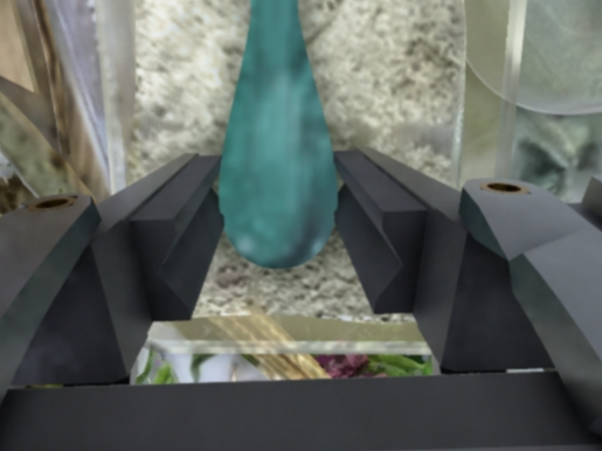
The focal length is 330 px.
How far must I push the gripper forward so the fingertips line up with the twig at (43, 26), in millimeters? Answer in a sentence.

Ignoring sideways offset, the twig at (43, 26) is ahead of the fingertips along the approach axis by 65 millimetres.

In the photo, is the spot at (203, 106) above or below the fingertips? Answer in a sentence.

The spot at (203, 106) appears above the fingertips in the photo.

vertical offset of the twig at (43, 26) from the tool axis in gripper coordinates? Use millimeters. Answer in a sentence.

The up/down move of the end effector in its own frame that lines it up with the twig at (43, 26) is 55 millimetres up.

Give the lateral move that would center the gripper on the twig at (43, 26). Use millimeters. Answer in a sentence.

Relative to the jaws, the side-to-side position of the twig at (43, 26) is 104 millimetres left.

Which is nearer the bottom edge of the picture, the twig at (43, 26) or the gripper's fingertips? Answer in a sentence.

The gripper's fingertips are nearer the bottom of the picture than the twig at (43, 26).

